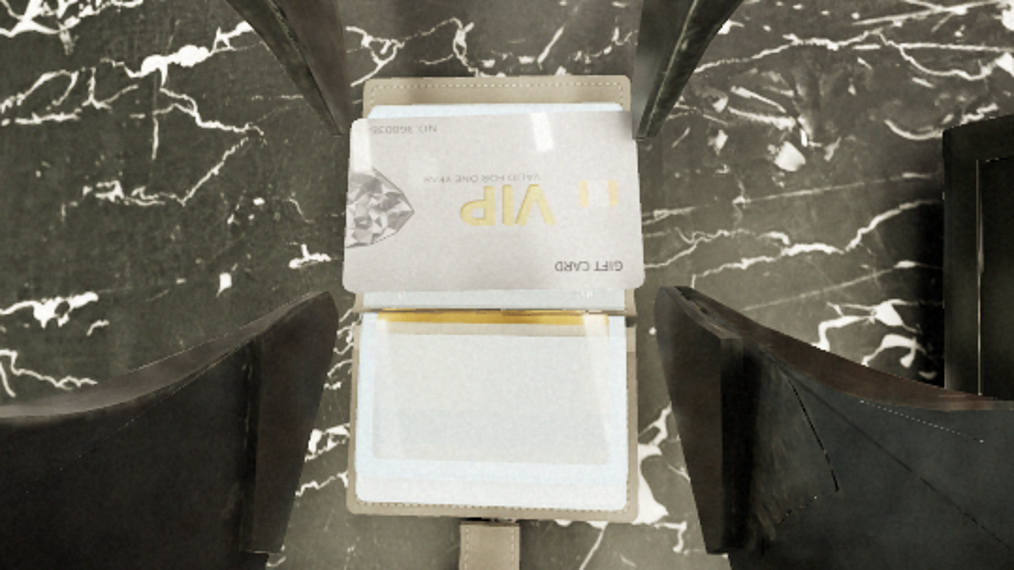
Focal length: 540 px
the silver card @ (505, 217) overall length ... 85 mm
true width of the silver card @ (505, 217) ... 54 mm
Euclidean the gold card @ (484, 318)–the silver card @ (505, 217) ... 54 mm
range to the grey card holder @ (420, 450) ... 194 mm
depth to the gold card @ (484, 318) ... 200 mm
